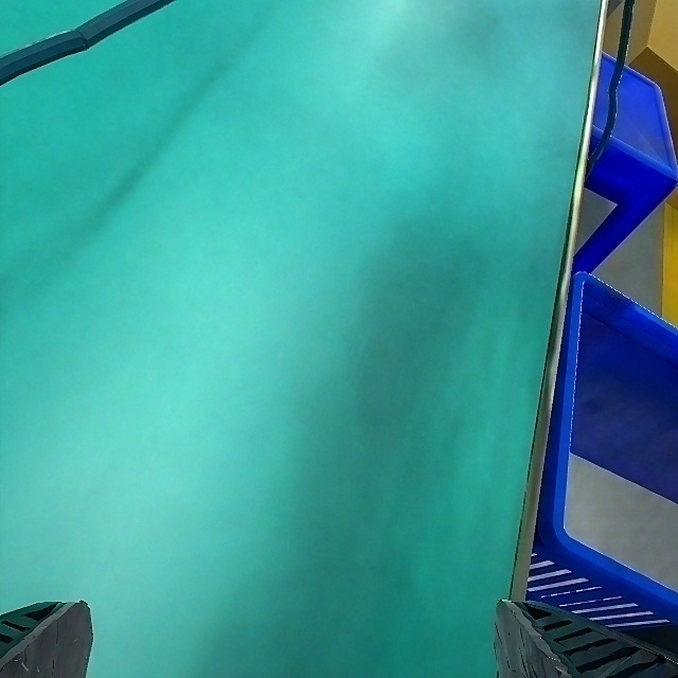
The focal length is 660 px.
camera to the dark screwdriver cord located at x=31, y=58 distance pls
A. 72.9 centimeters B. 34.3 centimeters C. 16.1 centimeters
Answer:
C.
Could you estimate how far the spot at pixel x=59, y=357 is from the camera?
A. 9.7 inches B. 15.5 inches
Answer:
A.
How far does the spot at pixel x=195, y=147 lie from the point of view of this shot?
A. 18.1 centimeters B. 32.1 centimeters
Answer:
B.
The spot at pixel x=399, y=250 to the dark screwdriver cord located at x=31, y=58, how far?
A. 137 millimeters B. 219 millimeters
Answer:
B.
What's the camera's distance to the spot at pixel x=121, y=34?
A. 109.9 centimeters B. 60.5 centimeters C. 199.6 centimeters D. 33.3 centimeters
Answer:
D.
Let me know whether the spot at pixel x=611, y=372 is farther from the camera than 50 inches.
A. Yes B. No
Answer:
B.
